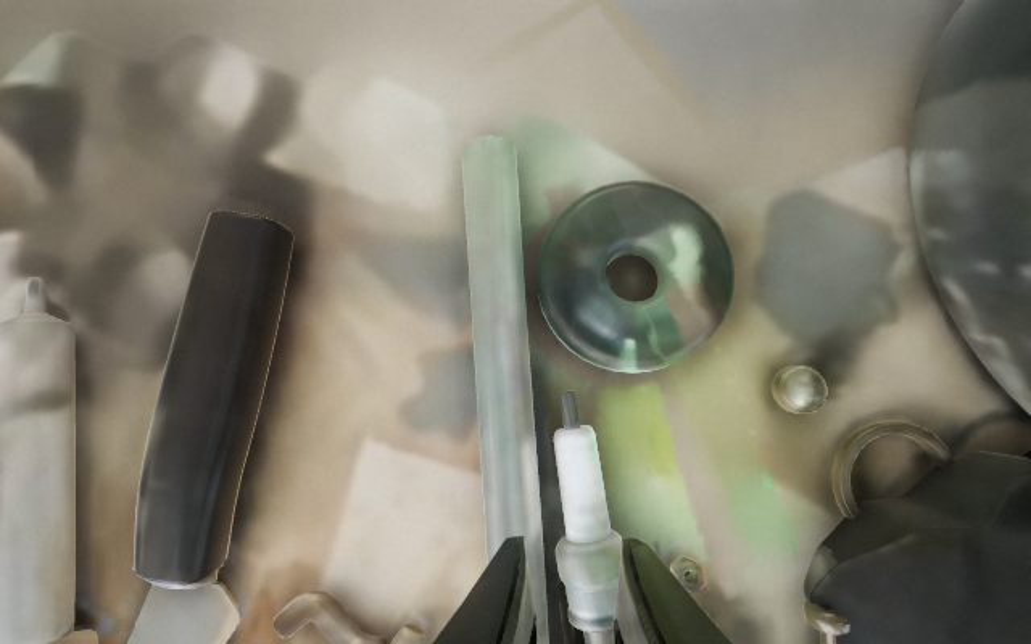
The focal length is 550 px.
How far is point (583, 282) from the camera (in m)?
0.124
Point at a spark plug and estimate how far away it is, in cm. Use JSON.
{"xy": [593, 598], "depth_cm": 11.6}
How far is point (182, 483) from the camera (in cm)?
11.9
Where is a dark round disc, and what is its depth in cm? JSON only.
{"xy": [583, 293], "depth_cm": 12.4}
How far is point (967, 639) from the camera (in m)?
0.095
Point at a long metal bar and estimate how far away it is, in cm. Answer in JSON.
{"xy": [508, 487], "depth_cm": 12.0}
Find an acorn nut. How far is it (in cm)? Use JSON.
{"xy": [793, 392], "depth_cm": 12.3}
